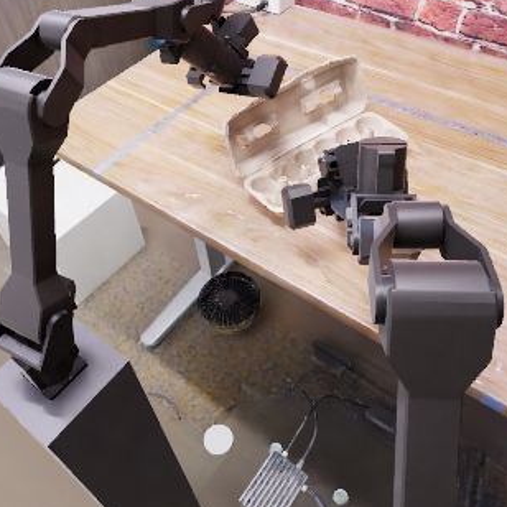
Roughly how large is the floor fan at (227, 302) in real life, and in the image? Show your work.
Actual size ≈ 21.1 cm
Endpoints: (197, 302), (261, 302)
Size in the image = 261 - 197 = 64 px
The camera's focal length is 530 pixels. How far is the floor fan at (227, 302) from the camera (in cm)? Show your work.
Depth = focal length * actual size / size in the image = 530 * 21.1 / 64 = 174.7 cm
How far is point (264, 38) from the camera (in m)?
1.281
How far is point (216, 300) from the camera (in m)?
1.719
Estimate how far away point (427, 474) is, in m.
0.378
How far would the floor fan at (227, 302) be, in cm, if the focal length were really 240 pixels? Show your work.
Depth = focal length * actual size / size in the image = 240 * 21.1 / 64 = 79.1 cm
